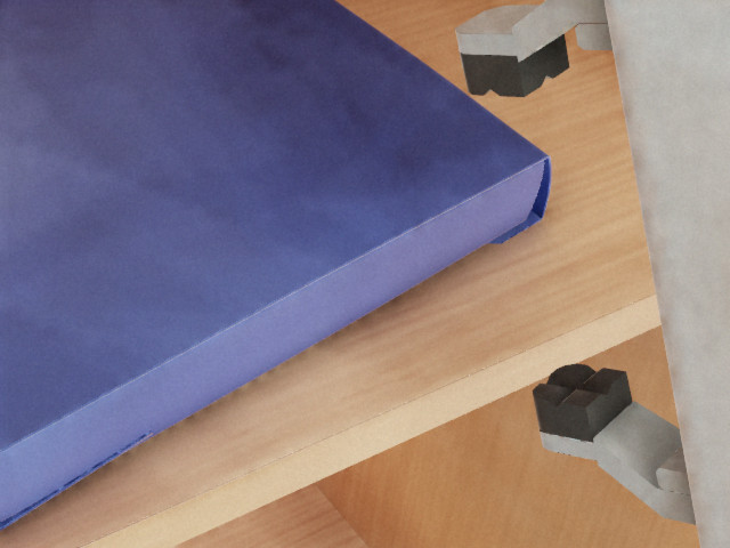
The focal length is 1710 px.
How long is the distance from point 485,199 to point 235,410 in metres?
0.11

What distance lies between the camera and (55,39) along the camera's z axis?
22.70 inches

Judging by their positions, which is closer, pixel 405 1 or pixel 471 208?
pixel 471 208

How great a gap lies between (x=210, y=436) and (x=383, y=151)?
0.12 m

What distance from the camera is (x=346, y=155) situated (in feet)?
1.81

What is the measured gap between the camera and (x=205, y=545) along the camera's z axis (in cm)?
99.2

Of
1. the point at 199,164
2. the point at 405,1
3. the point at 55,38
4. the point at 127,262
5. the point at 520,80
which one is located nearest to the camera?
the point at 520,80

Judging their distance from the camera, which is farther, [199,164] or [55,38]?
[55,38]

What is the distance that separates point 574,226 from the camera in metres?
0.60

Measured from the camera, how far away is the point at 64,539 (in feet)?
1.53

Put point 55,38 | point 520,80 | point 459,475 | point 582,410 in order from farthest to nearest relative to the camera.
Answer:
point 459,475 > point 55,38 > point 582,410 > point 520,80

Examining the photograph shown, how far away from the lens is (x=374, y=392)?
0.52m

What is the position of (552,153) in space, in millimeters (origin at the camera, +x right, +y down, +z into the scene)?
(69, -44, 626)

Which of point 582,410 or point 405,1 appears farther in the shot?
point 405,1

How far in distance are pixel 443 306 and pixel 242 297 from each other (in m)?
0.09

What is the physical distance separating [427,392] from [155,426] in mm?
87

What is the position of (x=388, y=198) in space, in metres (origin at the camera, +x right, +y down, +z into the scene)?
(0.007, -0.024, 0.540)

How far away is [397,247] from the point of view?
532 millimetres

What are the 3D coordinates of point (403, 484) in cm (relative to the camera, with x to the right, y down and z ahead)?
(2.1, 11.6, 94.7)

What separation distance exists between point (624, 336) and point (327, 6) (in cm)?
15.8

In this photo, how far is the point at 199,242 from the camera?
51.1 cm

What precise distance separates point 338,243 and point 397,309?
43 mm

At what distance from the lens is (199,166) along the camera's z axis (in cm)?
53.8
